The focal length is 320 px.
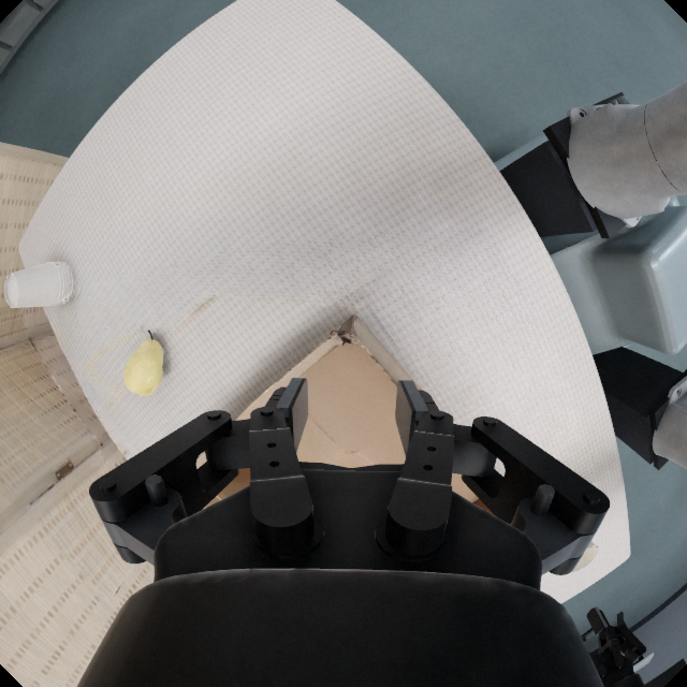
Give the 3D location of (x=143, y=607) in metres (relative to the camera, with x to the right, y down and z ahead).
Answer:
(-0.021, 0.028, 0.022)

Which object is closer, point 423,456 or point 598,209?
point 423,456

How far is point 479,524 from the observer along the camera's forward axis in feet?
0.19

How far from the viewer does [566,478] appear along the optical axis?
2.70 inches

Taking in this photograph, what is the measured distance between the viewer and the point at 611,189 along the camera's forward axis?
0.874 feet

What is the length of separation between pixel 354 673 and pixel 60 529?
0.68 metres

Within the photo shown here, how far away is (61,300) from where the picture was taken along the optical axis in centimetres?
38.7

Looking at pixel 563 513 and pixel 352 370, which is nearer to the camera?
pixel 563 513

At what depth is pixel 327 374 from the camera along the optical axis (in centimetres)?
40.3

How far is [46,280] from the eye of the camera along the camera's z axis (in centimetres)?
34.1

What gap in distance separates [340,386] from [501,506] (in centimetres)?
32.5

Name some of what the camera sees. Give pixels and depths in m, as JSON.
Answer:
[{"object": "white cup", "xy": [54, 276], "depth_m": 0.355}, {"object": "yellow pear", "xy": [141, 362], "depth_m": 0.367}]

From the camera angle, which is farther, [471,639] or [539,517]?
[539,517]

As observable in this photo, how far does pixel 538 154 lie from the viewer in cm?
34.4

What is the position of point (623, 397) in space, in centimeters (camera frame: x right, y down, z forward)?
(56.5, 11.0, 47.7)

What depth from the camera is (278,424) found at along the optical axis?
104mm

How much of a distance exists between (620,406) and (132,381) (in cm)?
85.4

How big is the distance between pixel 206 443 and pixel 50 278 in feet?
1.64
